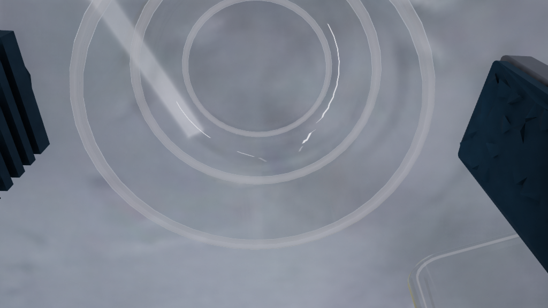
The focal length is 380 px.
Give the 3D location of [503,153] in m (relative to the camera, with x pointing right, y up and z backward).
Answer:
(0.042, 0.000, -0.068)

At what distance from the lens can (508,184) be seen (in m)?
0.066

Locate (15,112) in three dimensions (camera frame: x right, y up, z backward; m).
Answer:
(-0.047, 0.008, -0.069)

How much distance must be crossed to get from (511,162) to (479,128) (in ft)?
0.039

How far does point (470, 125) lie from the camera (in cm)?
7.8

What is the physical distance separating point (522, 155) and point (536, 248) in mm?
15

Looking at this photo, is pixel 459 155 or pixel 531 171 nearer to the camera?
pixel 531 171

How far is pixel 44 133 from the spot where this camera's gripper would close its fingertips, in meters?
0.045

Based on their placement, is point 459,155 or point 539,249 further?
point 459,155

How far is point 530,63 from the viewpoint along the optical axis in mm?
69

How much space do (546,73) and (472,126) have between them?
0.054 ft

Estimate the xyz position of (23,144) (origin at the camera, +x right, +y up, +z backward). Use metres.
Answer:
(-0.048, 0.002, -0.072)

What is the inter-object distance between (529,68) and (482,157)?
0.018 metres

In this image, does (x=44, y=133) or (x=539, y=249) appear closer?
(x=539, y=249)

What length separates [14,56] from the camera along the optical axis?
0.223 feet

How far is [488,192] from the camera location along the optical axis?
0.072 m

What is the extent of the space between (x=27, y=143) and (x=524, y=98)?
3.57 inches

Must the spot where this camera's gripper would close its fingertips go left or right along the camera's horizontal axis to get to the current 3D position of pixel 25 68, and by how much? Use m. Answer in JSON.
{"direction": "left", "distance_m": 0.044}

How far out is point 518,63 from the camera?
0.069 metres

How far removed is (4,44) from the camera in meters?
0.065

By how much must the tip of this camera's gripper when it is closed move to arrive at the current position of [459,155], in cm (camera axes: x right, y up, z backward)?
(4.5, -1.1, -0.7)

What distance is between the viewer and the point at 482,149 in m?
0.074

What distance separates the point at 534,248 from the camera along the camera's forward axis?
0.059 m
